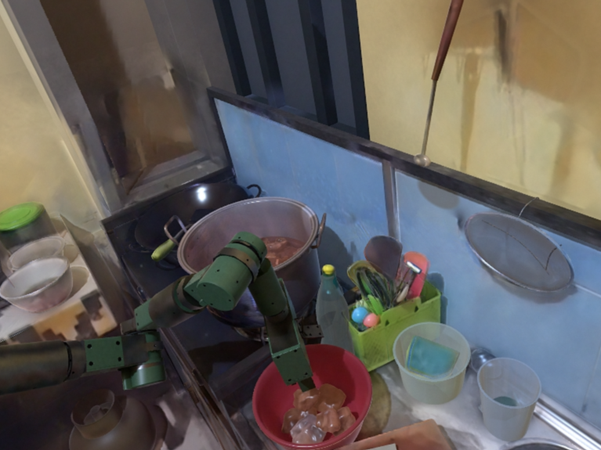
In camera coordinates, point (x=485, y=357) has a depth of 79.7 cm.
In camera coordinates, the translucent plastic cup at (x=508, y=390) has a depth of 74.4 cm.
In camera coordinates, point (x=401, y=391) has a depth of 82.2 cm.
